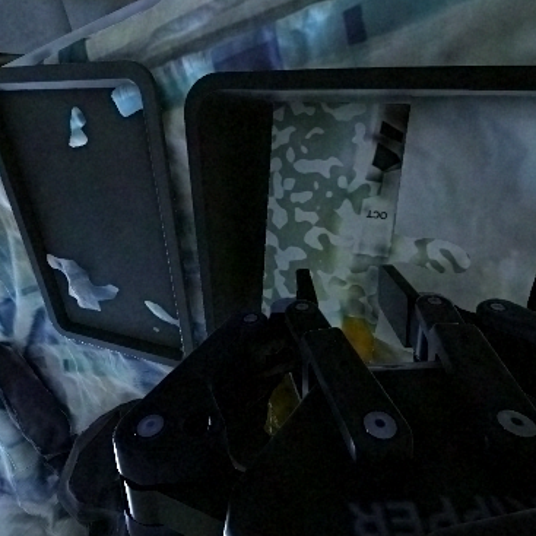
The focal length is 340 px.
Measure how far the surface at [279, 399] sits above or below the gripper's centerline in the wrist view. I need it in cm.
down: 18.2 centimeters

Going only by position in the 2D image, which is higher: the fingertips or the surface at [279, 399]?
the fingertips

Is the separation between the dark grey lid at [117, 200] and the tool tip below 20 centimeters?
no

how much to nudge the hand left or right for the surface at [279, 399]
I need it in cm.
left: 3.0 centimeters

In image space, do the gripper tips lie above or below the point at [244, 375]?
above

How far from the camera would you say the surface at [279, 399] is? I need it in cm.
33.5 centimeters

